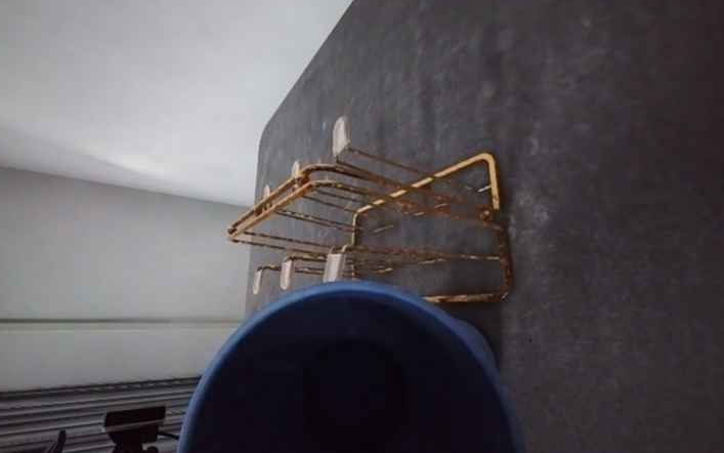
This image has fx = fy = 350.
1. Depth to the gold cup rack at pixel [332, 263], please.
about 235 millimetres
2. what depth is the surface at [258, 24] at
about 660 millimetres
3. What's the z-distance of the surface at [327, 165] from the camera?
about 209 millimetres
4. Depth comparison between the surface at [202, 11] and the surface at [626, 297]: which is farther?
the surface at [202, 11]
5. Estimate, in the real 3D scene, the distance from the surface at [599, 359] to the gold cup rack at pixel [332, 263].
about 179 millimetres
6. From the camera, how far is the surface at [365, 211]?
about 478 millimetres
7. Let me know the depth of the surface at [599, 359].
about 224 millimetres
